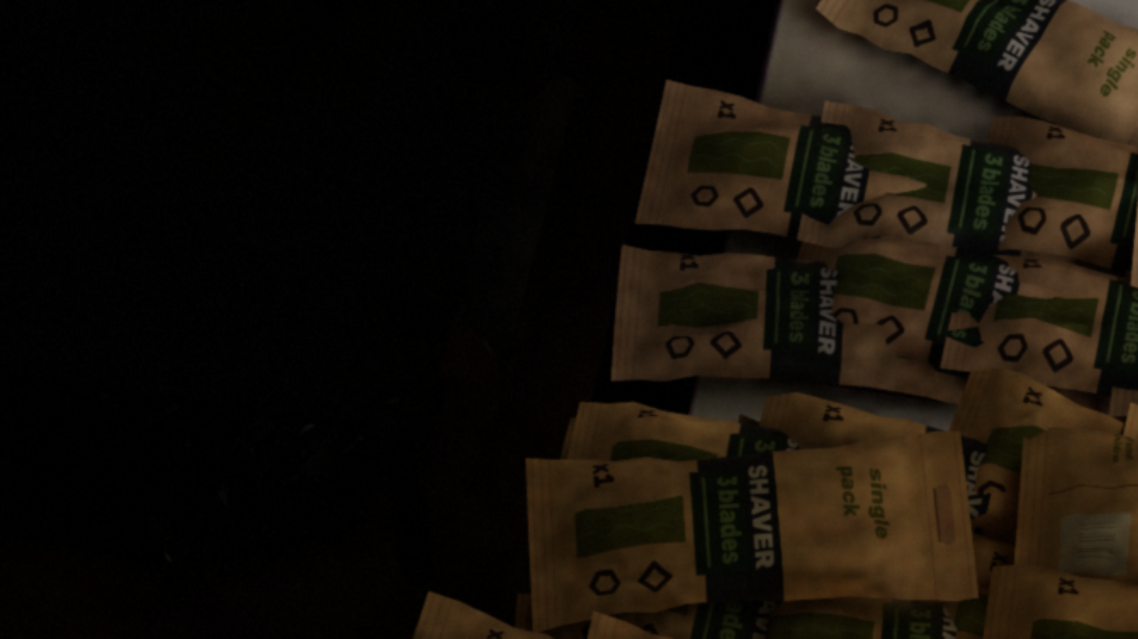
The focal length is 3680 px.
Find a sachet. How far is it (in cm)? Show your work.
Position in the image: (578, 512)
Endpoints: (529, 545), (969, 515)
Size in the image = √((969 - 529)² + (545 - 515)²) = 441 px
True size ≈ 15.3 cm
Depth = focal length × true size / size in the image = 3680 × 15.3 / 441 = 127.7 cm
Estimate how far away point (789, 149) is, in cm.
144.5
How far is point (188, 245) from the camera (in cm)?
184.9
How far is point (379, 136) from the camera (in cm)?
189.0
